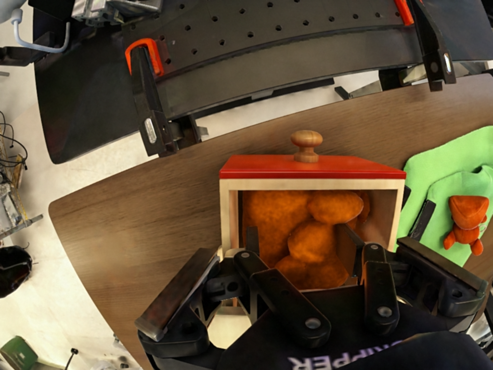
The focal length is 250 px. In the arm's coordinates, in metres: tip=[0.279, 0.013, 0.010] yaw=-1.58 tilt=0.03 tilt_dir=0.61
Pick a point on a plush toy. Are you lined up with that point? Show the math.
Plush toy: at (467, 216)
Where the gripper would land: (294, 231)
Gap right in the image ≈ 0.205 m
Gap up in the image ≈ -0.010 m, ignoring height (the point only appears above the landing spot because of the viewpoint)
Image right, in the arm's axes = (cos(yaw), sin(yaw)) = (cos(-1.58), sin(-1.58)) = (-0.009, -1.000)
Image up, in the arm's axes = (-sin(yaw), cos(yaw)) = (1.000, -0.009)
Move = gap right × image right + gap up × image up = 0.205 × (-0.009, -1.000) + (-0.010) × (1.000, -0.009) = (-0.012, -0.205) m
Target = tip + move = (0.279, 0.013) + (-0.012, -0.205) = (0.267, -0.192) m
Distance to move = √((-0.012)² + (-0.205)²) = 0.205 m
Lined up (within 0.02 m)? 0.205 ≥ 0.02, so no
